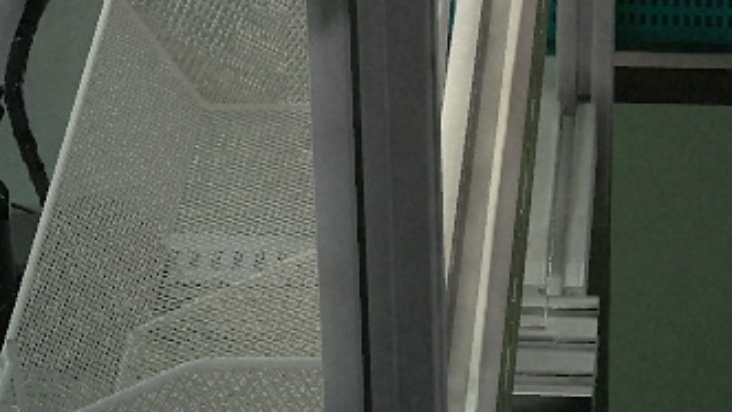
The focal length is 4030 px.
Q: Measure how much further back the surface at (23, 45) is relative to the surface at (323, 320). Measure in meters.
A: Just about 0.84 m.
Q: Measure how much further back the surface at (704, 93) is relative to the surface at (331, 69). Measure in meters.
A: Just about 1.20 m.
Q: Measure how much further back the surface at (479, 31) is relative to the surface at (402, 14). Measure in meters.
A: Just about 0.43 m.
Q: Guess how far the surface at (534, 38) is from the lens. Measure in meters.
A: The surface at (534, 38) sits about 1.42 m away.
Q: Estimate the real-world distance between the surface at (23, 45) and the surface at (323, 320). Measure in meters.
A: Around 0.86 m, point to point.
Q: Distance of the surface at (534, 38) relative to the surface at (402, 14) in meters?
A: Best guess: 0.43 m.
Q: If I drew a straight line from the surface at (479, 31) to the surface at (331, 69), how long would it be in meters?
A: Best guess: 0.42 m.
